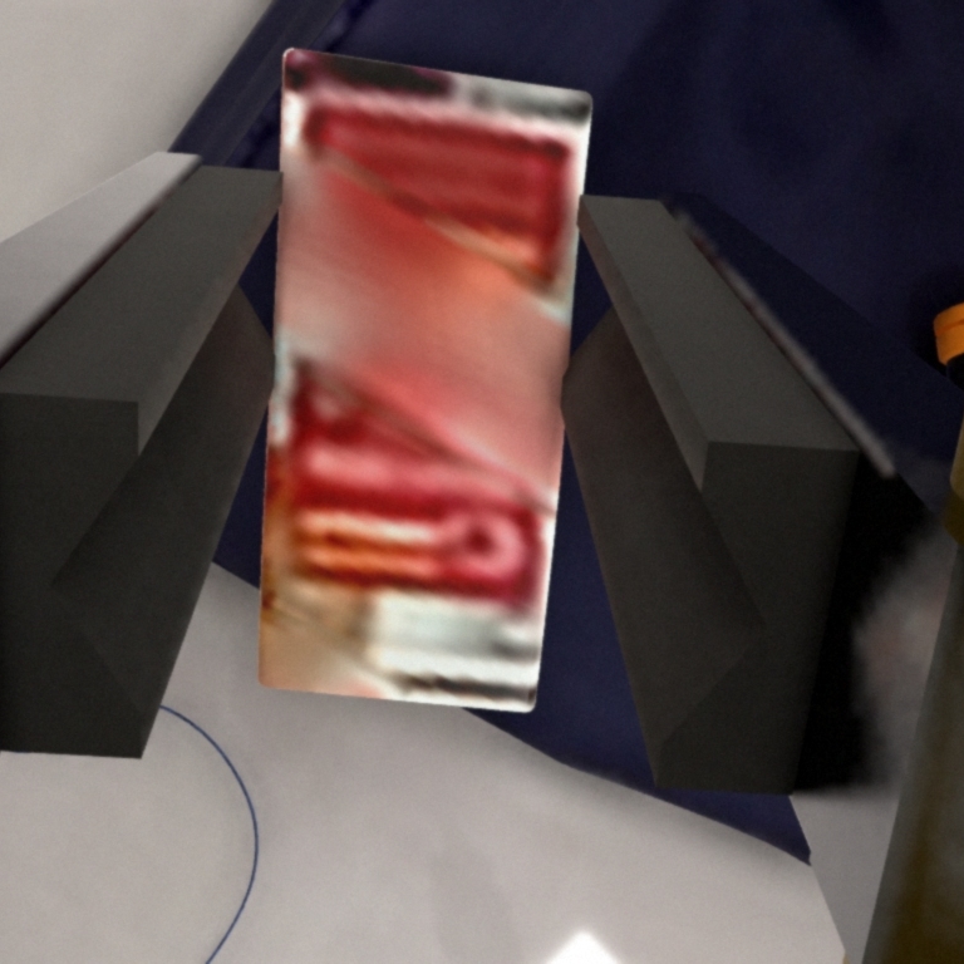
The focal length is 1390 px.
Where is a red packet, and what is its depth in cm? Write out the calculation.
Pixel: (389, 495)
Endpoints: (384, 698), (438, 70)
Apparent size = √((438 - 384)² + (698 - 70)²) = 630 px
Physical size ≈ 6.1 cm
Distance = focal length · physical size / apparent size = 1390 · 6.1 / 630 = 13.5 cm
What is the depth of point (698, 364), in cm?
8.0
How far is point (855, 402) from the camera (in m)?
0.073
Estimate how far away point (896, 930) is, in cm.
6.2
